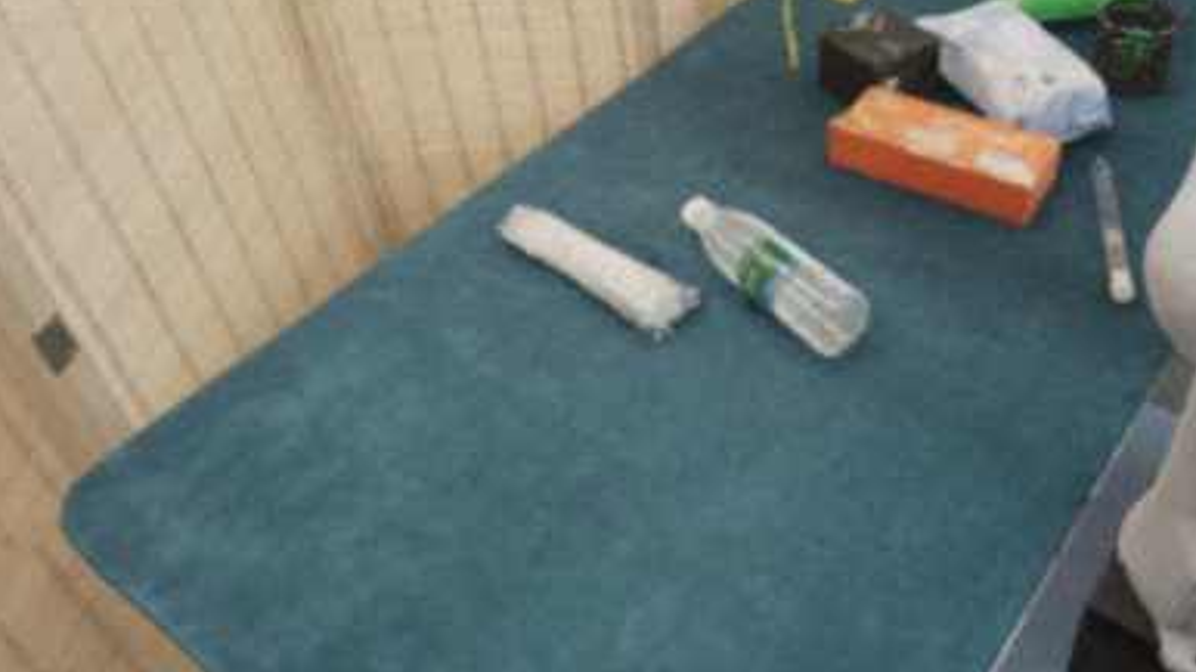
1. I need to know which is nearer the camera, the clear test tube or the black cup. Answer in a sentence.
In this photo, of the clear test tube and the black cup, the one closer to the camera is the clear test tube.
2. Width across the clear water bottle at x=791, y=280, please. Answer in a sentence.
Measured across, the clear water bottle at x=791, y=280 comes to 62 mm.
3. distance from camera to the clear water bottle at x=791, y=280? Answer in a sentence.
Relative to the camera, the clear water bottle at x=791, y=280 sits at a depth of 970 mm.
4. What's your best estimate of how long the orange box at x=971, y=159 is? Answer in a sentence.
Along its longest axis, the orange box at x=971, y=159 measures 230 mm.
